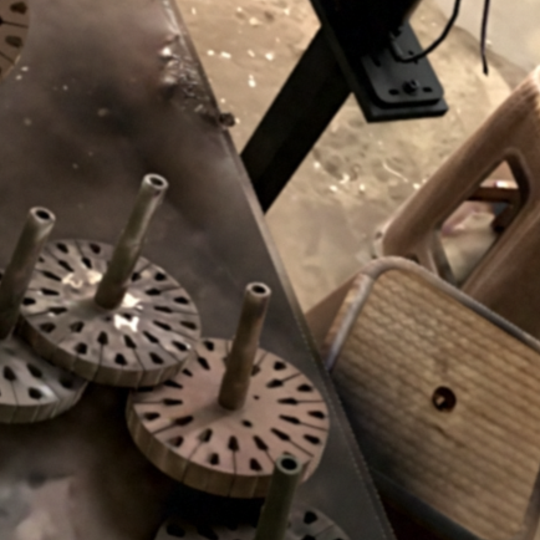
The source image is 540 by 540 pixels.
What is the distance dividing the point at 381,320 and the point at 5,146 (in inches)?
19.71

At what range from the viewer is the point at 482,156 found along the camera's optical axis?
1718 mm

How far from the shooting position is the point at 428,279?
4.071ft

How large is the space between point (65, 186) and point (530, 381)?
60.5 centimetres

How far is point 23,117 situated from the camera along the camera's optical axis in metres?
0.834

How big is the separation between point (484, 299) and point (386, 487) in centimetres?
65.0

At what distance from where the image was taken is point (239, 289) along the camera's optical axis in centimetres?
83.2

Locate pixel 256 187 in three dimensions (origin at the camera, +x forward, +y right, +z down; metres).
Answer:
(1.199, -0.014, -0.086)

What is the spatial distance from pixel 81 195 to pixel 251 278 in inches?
5.36

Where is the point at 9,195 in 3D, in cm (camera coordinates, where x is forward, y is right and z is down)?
(79.6, -18.1, -5.1)

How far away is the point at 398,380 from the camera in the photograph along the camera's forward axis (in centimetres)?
116.2

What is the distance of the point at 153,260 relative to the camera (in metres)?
0.816

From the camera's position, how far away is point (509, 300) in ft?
5.443

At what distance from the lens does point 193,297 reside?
32.03 inches

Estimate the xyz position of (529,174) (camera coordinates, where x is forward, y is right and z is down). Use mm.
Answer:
(1619, 357, -132)

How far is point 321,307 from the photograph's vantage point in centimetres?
127.1

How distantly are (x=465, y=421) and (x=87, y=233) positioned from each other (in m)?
0.513
